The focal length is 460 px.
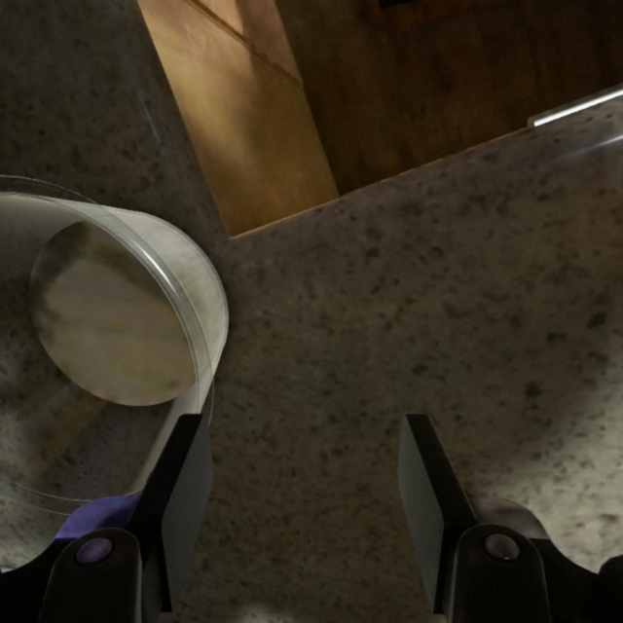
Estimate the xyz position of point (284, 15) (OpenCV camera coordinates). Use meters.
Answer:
(-0.056, -0.615, 0.953)

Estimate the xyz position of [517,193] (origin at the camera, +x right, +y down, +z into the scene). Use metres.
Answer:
(0.085, -0.049, 0.190)

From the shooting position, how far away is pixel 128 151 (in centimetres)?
21.1

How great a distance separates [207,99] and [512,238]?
0.261 meters

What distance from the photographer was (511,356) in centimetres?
21.2

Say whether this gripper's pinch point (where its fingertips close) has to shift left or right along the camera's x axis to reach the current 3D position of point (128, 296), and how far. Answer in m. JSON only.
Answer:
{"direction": "left", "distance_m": 0.083}

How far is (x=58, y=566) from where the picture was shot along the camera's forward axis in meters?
0.066

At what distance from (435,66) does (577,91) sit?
0.935 feet

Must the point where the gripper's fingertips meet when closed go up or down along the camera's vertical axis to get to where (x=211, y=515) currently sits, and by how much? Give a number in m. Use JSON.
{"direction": "down", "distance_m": 0.088}

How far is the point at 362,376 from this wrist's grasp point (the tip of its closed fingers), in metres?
0.114

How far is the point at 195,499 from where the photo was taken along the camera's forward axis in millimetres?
100

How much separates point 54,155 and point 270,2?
0.716 m

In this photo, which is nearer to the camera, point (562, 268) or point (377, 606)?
point (562, 268)

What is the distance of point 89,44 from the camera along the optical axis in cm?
19.9

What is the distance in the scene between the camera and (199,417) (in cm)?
10.8

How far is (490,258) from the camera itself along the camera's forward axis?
20.0cm

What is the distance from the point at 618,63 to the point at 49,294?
109.1 cm

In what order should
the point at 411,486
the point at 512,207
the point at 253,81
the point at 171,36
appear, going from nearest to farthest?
the point at 411,486 → the point at 512,207 → the point at 171,36 → the point at 253,81

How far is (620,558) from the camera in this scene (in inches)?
2.65

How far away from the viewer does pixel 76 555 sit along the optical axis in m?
0.068

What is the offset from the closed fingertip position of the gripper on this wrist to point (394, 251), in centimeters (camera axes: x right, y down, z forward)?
(3.9, -5.9, 8.9)

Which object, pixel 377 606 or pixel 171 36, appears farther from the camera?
pixel 171 36

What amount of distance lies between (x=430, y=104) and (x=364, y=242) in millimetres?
887

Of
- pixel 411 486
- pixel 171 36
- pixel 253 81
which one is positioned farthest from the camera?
pixel 253 81

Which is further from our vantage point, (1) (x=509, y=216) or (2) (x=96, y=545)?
(1) (x=509, y=216)

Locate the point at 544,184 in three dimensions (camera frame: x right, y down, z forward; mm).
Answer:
(95, -52, 187)

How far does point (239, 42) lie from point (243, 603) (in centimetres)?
52.5
